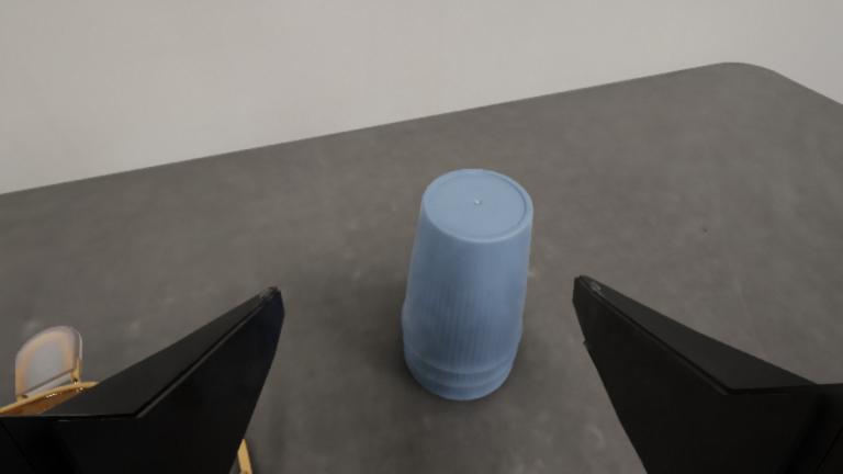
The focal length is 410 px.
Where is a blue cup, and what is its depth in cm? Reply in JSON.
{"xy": [452, 316], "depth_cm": 22.9}
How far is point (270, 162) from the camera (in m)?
0.48
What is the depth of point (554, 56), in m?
0.57
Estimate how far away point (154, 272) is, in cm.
37.1
